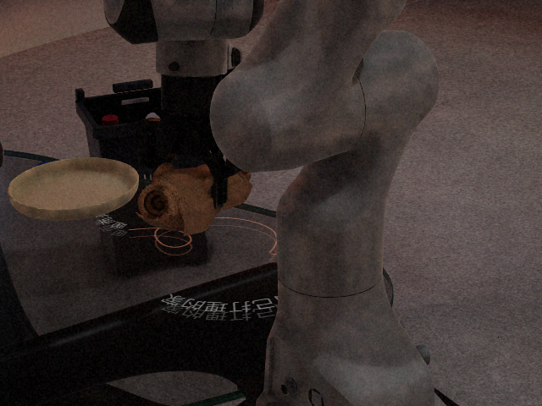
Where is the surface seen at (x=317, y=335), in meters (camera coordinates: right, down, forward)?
(0.047, 0.134, 1.243)

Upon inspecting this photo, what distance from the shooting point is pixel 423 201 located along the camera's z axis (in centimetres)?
272.5

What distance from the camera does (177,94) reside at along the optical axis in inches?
58.45

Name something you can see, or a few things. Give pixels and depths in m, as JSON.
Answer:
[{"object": "brown rolled cylinder", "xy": [184, 211], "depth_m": 1.463}, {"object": "beige plate", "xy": [66, 193], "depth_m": 1.854}]

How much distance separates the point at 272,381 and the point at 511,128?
6.418 feet

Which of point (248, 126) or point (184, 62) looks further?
point (184, 62)

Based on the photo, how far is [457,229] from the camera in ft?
8.482

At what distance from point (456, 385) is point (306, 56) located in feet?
3.478

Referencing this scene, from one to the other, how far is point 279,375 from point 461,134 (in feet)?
6.246

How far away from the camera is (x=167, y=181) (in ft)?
4.833

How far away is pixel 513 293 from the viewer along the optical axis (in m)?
2.319

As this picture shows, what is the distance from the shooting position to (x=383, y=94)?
1177mm

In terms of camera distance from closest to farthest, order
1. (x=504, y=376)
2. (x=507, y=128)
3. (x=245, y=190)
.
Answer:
(x=245, y=190), (x=504, y=376), (x=507, y=128)

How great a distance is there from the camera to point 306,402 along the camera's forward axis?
1268 mm

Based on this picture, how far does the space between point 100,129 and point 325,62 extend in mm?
1246

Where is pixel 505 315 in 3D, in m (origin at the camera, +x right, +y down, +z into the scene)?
(0.427, 0.206, 2.240)

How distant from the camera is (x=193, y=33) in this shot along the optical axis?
1379 millimetres

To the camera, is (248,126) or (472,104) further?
(472,104)
